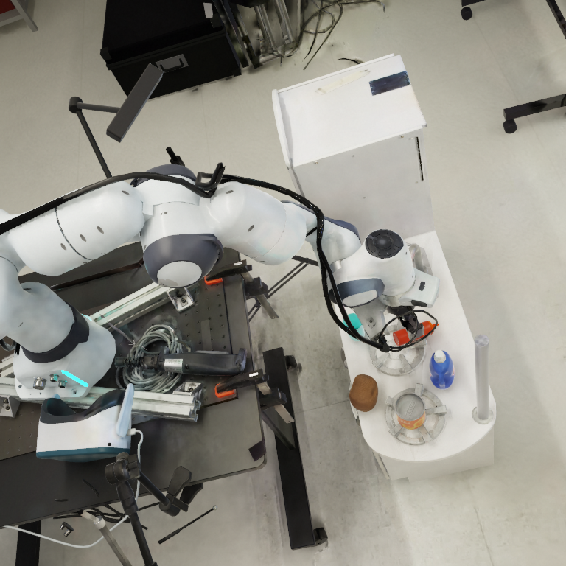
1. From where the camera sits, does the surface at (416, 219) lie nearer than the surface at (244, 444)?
No
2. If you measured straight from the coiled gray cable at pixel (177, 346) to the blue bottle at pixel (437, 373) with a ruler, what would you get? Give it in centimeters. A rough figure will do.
Approximately 56 centimeters
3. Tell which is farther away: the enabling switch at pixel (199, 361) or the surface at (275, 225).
The enabling switch at pixel (199, 361)
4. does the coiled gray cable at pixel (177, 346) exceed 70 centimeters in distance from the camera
Yes
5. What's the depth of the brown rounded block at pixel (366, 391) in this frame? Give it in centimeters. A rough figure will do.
Approximately 146 centimeters
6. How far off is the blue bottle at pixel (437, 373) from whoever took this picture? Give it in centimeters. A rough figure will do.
Approximately 142 centimeters
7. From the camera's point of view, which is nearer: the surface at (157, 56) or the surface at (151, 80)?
The surface at (151, 80)
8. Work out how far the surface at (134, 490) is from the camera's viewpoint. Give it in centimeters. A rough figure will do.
Approximately 122 centimeters
